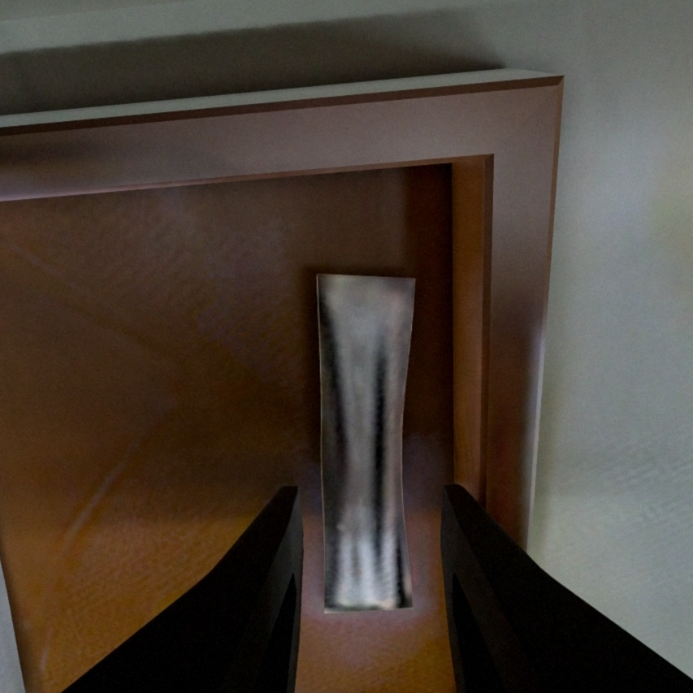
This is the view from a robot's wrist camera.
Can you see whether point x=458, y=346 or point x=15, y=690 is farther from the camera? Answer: point x=15, y=690
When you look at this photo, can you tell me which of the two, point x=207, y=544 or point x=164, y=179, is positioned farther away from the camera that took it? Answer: point x=207, y=544
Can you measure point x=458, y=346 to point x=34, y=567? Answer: 4.2 inches
